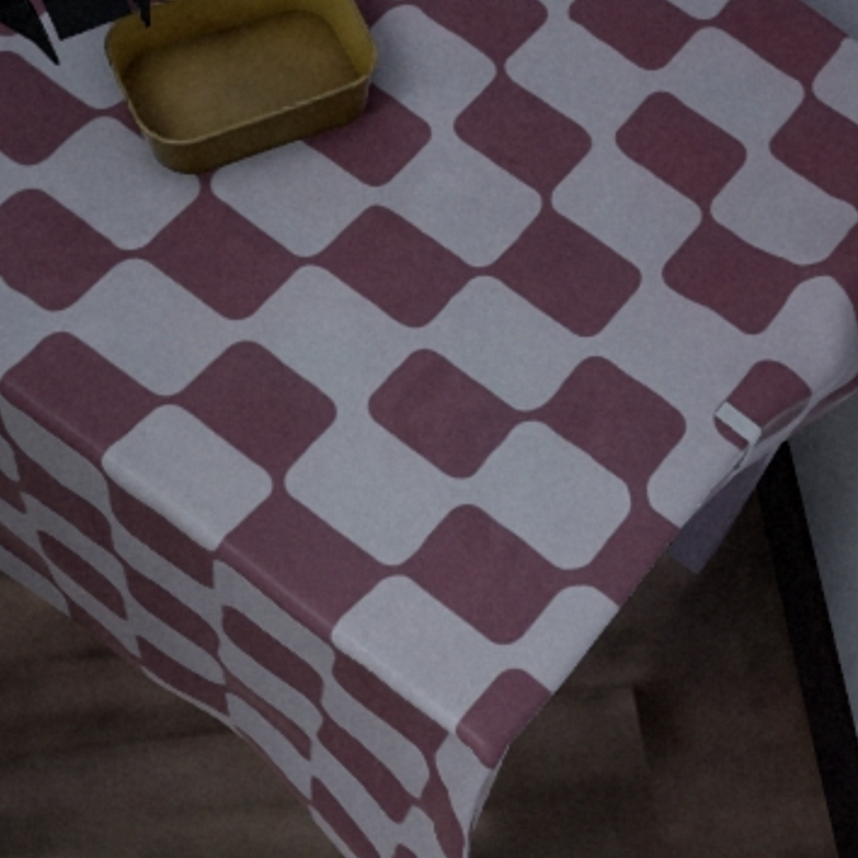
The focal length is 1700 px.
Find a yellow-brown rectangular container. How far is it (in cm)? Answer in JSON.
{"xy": [316, 42], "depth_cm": 119.2}
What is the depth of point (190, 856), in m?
1.707
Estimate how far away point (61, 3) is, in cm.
92.1
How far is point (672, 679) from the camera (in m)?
1.868
